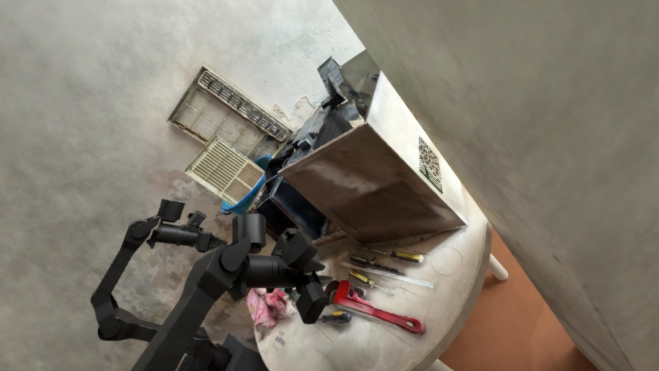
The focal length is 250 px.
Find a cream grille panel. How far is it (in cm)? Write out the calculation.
Location: (232, 178)
Opposite edges: (210, 190), (239, 151)
Apparent span = √((239 − 210)² + (190 − 151)²) = 49 px
True span ≈ 21.5 cm
Distance from the camera = focal length × true span ÷ apparent span = 250 × 21.5 ÷ 49 = 109.7 cm
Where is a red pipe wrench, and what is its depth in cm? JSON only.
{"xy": [343, 298], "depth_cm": 65.8}
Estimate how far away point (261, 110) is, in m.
1.110
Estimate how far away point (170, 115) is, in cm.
108.2
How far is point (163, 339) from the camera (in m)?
0.303
